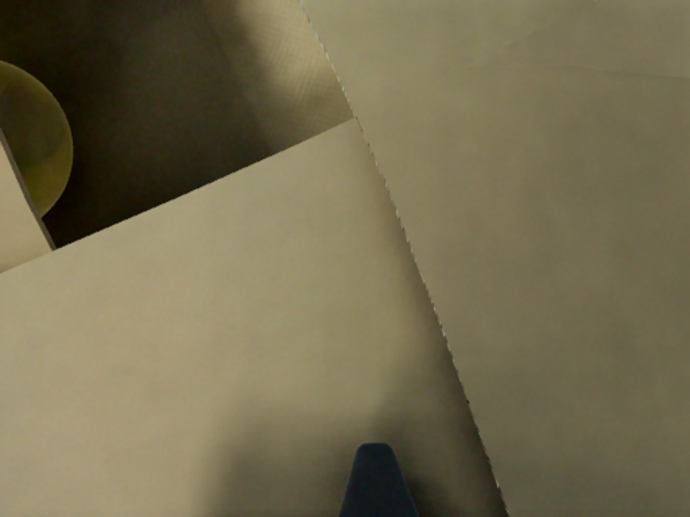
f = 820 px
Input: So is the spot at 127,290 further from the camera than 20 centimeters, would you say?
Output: No.
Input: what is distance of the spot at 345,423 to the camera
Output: About 13.2 centimeters.
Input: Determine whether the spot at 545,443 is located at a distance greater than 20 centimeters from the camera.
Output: No.
